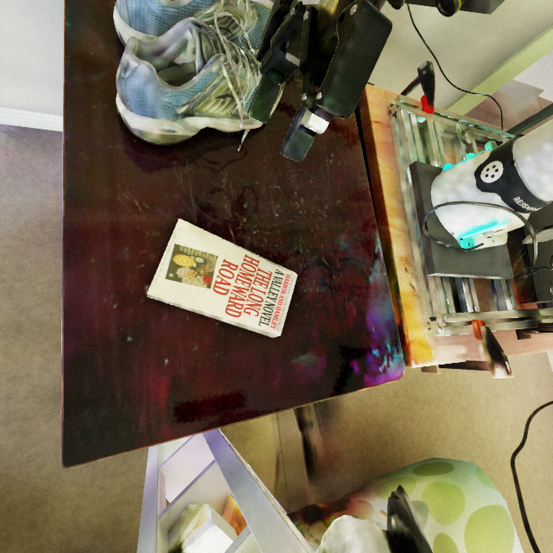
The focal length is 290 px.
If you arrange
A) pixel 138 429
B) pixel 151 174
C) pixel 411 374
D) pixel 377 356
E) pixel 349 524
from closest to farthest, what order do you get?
pixel 349 524 < pixel 138 429 < pixel 151 174 < pixel 377 356 < pixel 411 374

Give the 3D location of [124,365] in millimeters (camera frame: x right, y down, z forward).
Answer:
(-173, 101, 334)

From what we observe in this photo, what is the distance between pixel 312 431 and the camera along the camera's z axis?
120.6cm

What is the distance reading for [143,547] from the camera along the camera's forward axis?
0.416 m

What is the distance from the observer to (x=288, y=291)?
426mm

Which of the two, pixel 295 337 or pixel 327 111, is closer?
pixel 327 111

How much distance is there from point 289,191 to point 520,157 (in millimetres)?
349

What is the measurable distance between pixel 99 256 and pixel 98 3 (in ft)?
1.234

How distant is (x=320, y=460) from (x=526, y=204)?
1.152 metres

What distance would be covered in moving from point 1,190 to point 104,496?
3.413 ft

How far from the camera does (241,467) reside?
1.429 feet

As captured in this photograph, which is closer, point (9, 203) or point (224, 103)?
point (224, 103)

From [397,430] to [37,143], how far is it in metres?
1.892

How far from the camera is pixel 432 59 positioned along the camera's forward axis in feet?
3.377

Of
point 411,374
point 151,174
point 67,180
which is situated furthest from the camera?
point 411,374

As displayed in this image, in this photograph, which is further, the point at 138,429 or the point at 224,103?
the point at 224,103

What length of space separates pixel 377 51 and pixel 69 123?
1.227 ft

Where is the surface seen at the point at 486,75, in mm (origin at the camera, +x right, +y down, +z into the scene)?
(817, -784, 1139)

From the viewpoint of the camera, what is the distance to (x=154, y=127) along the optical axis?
37.5 centimetres

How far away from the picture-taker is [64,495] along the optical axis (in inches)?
33.99

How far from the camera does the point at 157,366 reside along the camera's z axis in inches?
13.65

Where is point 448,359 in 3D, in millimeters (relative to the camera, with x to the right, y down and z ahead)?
(325, 158, 553)

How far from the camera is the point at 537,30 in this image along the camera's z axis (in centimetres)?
97.9
